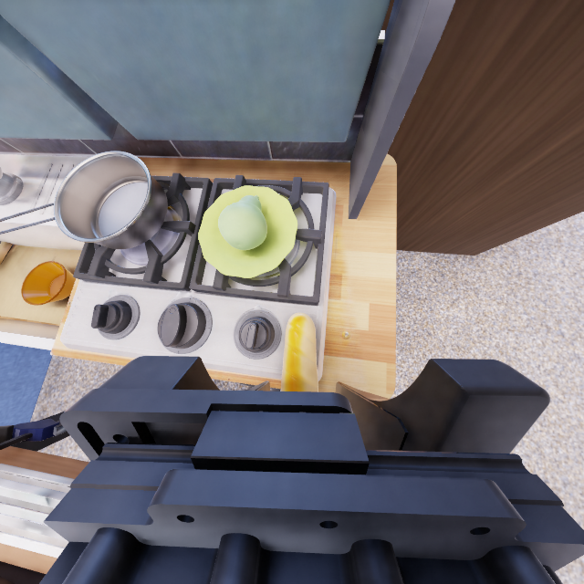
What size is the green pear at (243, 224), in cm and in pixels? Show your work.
Real size ≈ 3.8 cm
Edge pixels: (220, 232), (264, 217)
Size in the image = √((264 - 220)² + (232 - 217)²) = 46 px
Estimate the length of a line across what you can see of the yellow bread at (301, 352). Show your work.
Real size ≈ 2.8 cm
Edge pixels: (284, 352), (315, 352)
Size in the image = 315 - 284 = 31 px
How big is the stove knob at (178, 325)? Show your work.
Real size ≈ 4.7 cm
Edge pixels: (158, 325), (205, 325)
Size in the image = 205 - 158 = 47 px
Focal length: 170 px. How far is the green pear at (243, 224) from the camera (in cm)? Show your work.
Distance from the camera = focal length · real size / size in the image = 170 · 3.8 / 46 = 14.0 cm
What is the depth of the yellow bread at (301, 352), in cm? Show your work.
Distance from the camera = focal length · real size / size in the image = 170 · 2.8 / 31 = 15.4 cm
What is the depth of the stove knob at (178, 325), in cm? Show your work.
Distance from the camera = focal length · real size / size in the image = 170 · 4.7 / 47 = 17.0 cm
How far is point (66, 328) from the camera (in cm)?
19.3
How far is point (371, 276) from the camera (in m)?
0.191
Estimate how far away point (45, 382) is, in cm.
74.1
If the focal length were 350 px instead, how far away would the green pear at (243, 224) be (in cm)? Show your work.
Distance from the camera = focal length · real size / size in the image = 350 · 3.8 / 46 = 28.9 cm
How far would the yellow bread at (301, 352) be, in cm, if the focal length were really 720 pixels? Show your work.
Distance from the camera = focal length · real size / size in the image = 720 · 2.8 / 31 = 65.0 cm
